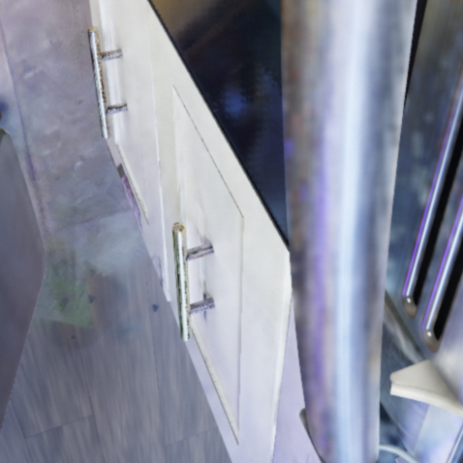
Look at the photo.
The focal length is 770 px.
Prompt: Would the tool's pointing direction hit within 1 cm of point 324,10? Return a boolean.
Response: False

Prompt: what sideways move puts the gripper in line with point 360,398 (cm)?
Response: Right by 2.3 cm.

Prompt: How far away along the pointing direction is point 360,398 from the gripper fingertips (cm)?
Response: 7.0 cm.

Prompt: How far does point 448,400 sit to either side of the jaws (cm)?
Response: Right by 5.3 cm.

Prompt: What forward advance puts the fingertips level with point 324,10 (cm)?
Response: 6.3 cm.

